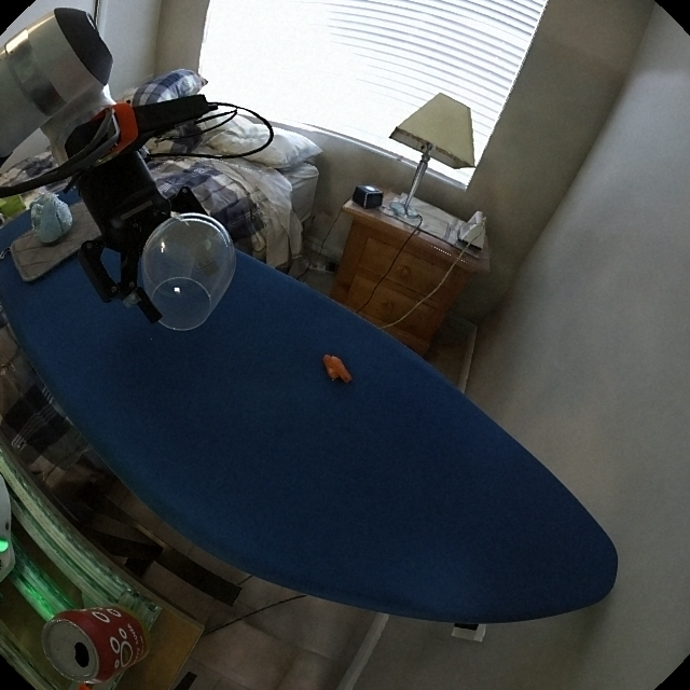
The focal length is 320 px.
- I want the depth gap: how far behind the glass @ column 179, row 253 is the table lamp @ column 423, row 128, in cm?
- Estimated 64.6 cm.
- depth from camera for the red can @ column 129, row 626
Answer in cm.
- That's 15.4 cm.
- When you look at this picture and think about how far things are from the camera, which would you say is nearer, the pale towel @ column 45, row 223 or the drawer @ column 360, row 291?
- The pale towel.
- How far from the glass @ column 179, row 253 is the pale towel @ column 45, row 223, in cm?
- It's about 42.1 cm.
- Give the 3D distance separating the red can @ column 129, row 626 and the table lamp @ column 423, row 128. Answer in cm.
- Close to 128.3 cm.
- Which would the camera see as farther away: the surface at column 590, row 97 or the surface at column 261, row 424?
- The surface at column 590, row 97 is the more distant one.
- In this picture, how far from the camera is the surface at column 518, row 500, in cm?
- Estimated at 30.7 cm.
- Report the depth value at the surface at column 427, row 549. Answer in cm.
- Roughly 26.2 cm.
